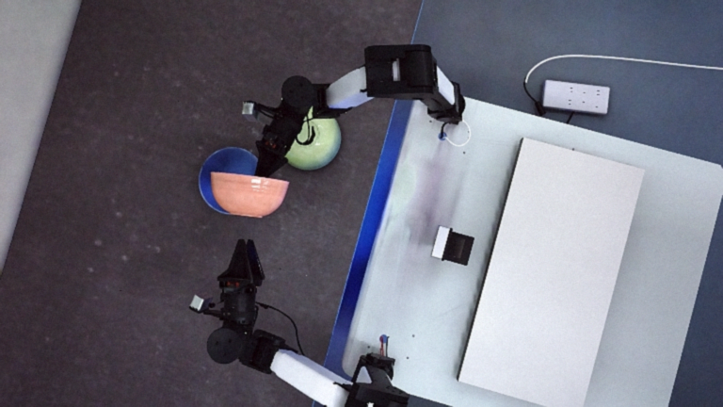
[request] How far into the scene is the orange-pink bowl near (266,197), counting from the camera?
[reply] 1.25 m.
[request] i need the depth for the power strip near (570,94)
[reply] 2.29 m.
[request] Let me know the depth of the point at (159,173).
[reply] 1.59 m.
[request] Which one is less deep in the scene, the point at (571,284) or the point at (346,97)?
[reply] The point at (346,97).
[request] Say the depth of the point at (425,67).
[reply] 1.18 m.
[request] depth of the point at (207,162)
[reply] 1.52 m.
